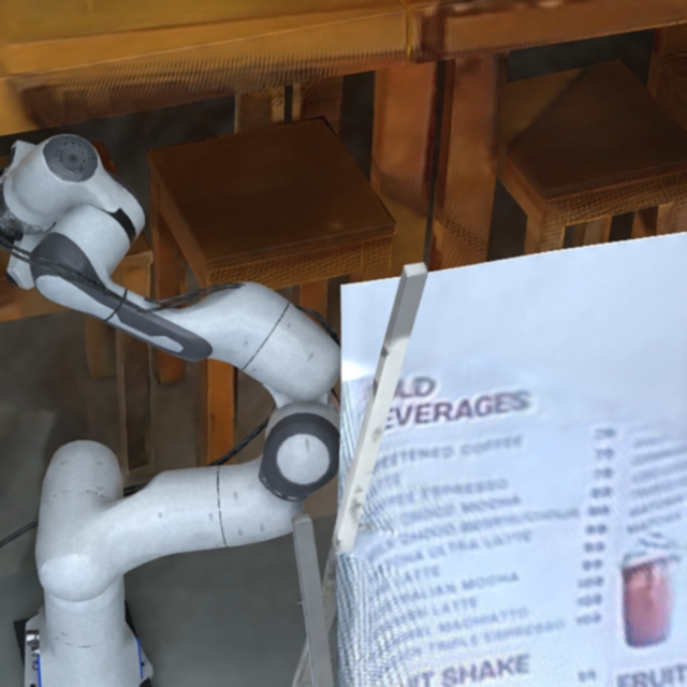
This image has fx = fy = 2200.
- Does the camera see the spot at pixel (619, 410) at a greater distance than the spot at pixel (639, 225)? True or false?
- False
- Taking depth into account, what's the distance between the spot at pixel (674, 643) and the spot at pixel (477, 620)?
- 25 centimeters
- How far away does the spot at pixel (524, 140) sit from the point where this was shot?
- 349 centimeters
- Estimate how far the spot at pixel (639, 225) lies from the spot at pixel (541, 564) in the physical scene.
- 155 centimeters
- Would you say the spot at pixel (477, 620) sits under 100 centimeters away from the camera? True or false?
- False
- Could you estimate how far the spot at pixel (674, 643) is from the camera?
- 255 centimeters
